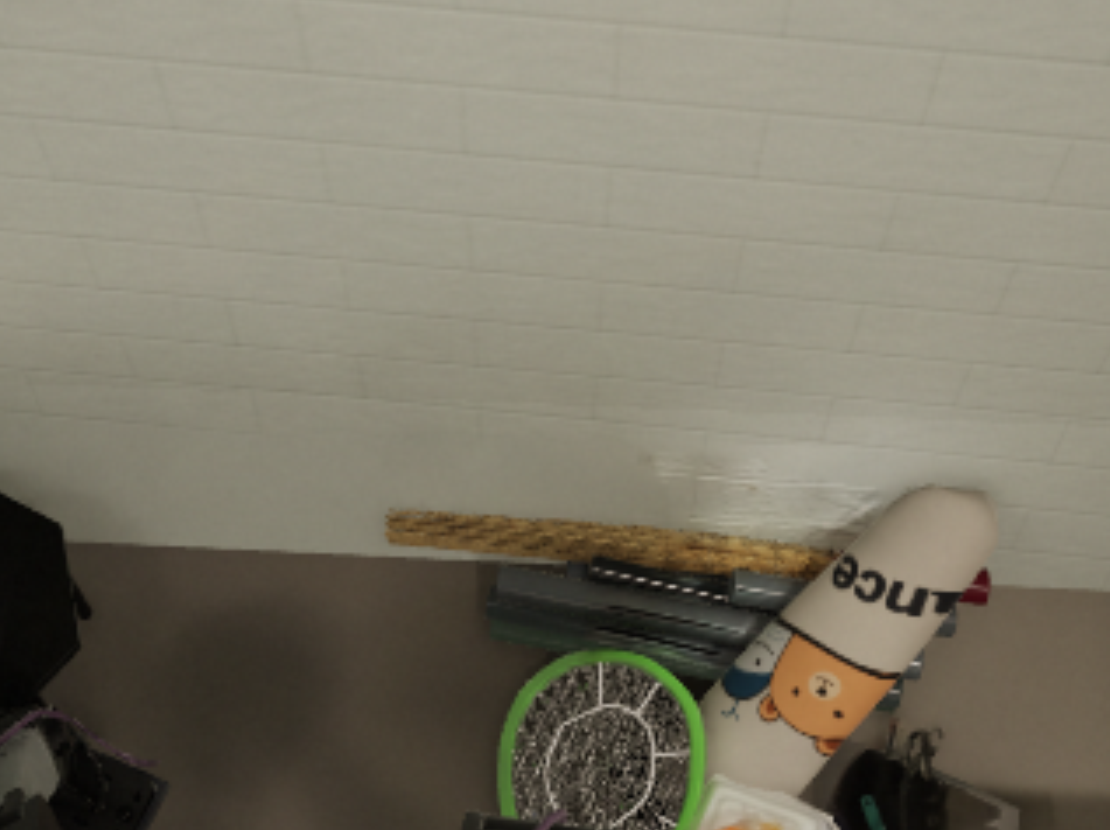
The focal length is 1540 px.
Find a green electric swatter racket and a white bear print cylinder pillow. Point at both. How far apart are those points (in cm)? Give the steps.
Green electric swatter racket: pixel (509, 758), depth ≈ 155.4 cm
White bear print cylinder pillow: pixel (870, 642), depth ≈ 146.2 cm
Difference across the image ≈ 36.6 cm
Depth difference = 155.4 − 146.2 = 9.2 cm
Total distance = √(difference across the image² + depth difference²) = √(36.6² + 9.2²) = 37.7 cm
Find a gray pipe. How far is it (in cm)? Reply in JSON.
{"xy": [600, 607], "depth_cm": 158.3}
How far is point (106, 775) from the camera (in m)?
1.32
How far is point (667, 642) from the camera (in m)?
1.59
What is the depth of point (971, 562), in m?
1.48
